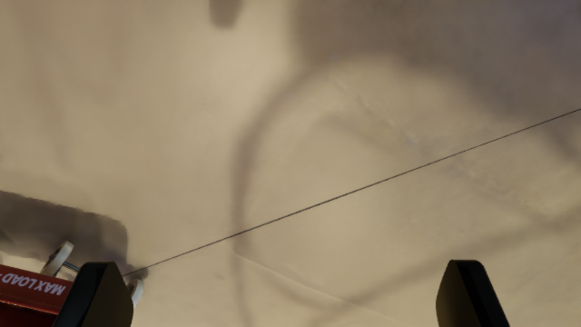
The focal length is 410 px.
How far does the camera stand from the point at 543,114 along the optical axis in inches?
6.11

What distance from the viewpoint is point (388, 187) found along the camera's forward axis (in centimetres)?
18.4

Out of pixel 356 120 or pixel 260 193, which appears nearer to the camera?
pixel 356 120

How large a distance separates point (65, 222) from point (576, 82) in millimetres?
236

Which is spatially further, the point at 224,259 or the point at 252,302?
the point at 252,302

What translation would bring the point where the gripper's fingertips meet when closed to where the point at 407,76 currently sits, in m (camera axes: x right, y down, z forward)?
(0.044, -0.055, 0.040)

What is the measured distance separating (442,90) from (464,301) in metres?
0.087

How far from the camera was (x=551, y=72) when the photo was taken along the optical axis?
144mm

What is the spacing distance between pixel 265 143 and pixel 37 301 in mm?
129

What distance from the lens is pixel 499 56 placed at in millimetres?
142

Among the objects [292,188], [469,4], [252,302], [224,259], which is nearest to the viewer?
[469,4]

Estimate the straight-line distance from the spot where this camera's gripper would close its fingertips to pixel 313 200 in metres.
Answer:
0.084

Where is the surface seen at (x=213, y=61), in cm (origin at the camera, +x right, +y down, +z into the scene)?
(-2.8, -3.7, 15.1)

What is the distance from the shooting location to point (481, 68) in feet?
0.477

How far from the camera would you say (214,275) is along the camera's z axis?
0.235 m

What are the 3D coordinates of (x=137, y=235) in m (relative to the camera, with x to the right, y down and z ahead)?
(-0.081, 0.038, 0.217)

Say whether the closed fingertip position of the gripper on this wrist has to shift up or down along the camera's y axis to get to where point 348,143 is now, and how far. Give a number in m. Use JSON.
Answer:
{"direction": "up", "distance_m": 0.032}

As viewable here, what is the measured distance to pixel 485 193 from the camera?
0.182 metres

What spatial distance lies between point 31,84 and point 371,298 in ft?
0.656

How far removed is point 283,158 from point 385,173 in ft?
0.147

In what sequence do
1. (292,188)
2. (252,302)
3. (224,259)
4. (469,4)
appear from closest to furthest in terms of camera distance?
1. (469,4)
2. (292,188)
3. (224,259)
4. (252,302)

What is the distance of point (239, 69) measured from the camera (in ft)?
0.499

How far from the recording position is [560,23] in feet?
0.439

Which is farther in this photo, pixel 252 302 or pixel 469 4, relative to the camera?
pixel 252 302

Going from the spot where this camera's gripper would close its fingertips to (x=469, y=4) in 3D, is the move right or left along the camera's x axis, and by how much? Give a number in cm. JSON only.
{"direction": "right", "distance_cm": 5.9}

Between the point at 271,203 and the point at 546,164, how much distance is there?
0.119 metres

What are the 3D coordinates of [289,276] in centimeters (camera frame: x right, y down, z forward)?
(-0.1, 6.3, 23.1)
